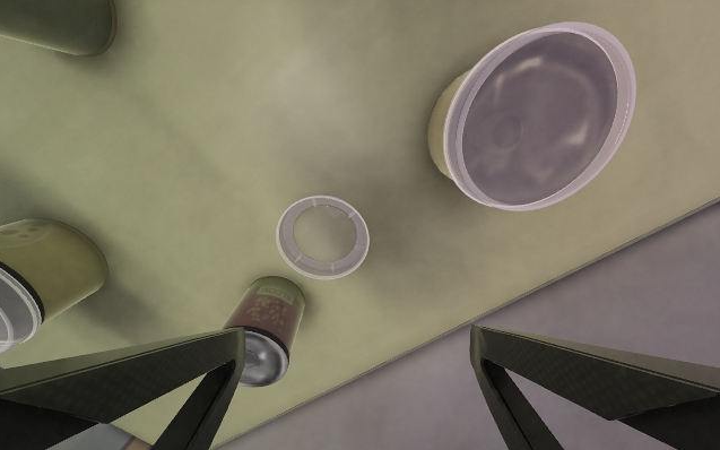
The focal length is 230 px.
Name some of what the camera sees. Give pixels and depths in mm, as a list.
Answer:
- cylindrical container (66, 256): 175 mm

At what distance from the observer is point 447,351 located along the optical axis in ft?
0.735

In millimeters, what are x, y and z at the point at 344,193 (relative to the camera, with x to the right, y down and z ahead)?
(-12, -24, 178)

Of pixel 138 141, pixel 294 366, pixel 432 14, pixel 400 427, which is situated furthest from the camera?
pixel 294 366

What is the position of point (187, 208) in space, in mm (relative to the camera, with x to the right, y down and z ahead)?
(-137, -13, 183)

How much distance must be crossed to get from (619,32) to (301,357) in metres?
0.359

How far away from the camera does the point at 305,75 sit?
14.8 centimetres

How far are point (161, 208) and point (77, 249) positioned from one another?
0.074 meters

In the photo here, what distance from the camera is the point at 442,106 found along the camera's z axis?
135 mm

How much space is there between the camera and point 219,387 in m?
0.069

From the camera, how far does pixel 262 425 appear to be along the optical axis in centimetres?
29.7

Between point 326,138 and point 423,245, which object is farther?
point 423,245

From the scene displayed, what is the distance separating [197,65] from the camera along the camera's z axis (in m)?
0.146

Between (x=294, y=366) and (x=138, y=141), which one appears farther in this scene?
(x=294, y=366)

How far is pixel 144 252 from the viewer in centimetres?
19.8

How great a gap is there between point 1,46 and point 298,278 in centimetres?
23.9

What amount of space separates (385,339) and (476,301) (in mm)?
98

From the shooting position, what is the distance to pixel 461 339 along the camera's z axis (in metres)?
0.224
